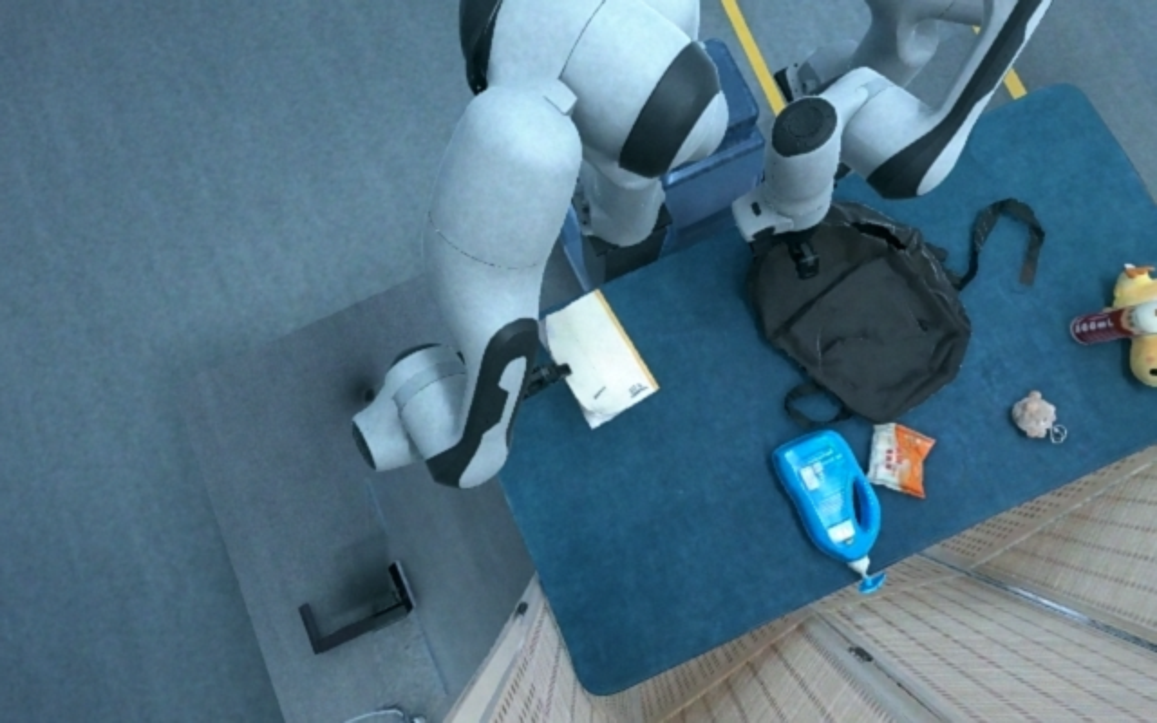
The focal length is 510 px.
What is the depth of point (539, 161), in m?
0.355
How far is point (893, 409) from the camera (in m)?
0.950
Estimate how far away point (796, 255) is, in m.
0.823
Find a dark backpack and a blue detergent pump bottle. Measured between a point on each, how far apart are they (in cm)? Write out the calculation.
Dark backpack: at (904, 313), depth ~ 97.6 cm
Blue detergent pump bottle: at (825, 479), depth ~ 91.4 cm
Offset across the image ~ 35.3 cm
Depth offset = 97.6 - 91.4 = 6.2 cm
Straight-line distance = sqrt(offset across the image**2 + depth offset**2) = sqrt(35.3**2 + 6.2**2) = 35.8 cm
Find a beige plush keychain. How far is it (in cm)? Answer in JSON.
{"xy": [1024, 414], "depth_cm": 93.6}
